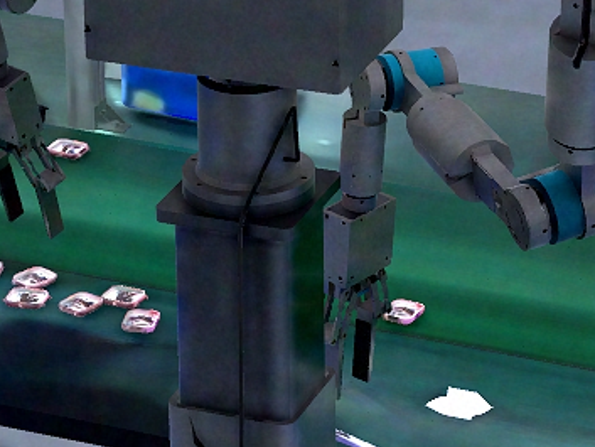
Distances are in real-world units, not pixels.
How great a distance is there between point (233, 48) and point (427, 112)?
0.972 ft

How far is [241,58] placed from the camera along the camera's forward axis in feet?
12.498

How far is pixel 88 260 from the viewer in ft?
15.593

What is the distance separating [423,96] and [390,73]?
0.238 feet

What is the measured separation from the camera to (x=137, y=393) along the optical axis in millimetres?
4437

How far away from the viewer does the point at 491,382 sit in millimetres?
4454

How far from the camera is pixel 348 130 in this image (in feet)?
13.560

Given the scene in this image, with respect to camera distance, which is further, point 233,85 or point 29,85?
point 29,85

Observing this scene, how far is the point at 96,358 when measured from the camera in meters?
4.518

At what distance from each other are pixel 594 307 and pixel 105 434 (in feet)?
2.066

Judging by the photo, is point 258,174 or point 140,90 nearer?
point 258,174

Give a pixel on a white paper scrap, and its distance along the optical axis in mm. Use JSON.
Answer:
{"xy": [459, 409], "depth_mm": 4392}

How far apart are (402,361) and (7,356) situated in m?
0.456

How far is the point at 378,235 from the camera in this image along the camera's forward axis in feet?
13.797

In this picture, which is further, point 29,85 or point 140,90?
point 140,90

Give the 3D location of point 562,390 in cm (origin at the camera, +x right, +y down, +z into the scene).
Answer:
(29.9, 18.8, 443.3)

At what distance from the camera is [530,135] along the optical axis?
16.644 ft

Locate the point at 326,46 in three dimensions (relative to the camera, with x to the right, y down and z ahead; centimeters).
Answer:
(2.8, -17.0, 376.9)
